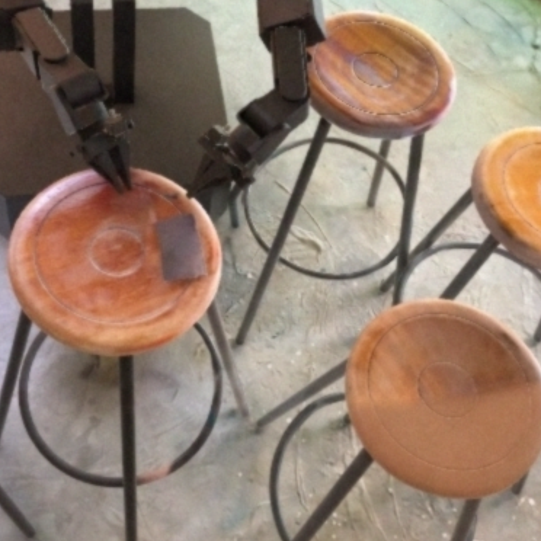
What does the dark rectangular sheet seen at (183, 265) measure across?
About 0.07m
